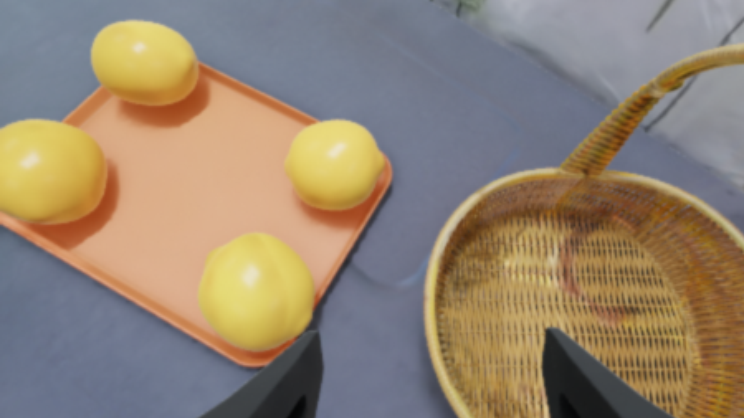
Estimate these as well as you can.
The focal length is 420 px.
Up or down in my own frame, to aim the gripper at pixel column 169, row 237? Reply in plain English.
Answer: Go down.
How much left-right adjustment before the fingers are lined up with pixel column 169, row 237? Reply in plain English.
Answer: Probably 9.0 inches to the left.
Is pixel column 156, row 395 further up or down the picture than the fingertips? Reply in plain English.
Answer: In the picture, pixel column 156, row 395 appears further down.
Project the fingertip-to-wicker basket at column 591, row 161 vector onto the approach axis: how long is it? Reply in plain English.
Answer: Roughly 8.6 inches.
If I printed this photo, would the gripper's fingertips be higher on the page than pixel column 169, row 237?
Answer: No.
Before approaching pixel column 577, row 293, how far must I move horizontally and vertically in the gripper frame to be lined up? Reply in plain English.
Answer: It's 5.1 inches to the right and 6.0 inches down.
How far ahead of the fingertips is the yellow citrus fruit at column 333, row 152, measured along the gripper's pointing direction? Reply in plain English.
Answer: The yellow citrus fruit at column 333, row 152: 8.9 inches.
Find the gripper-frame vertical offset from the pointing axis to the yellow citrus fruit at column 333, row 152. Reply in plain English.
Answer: It's 1.0 inches down.
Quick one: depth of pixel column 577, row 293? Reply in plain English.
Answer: About 14.5 inches.
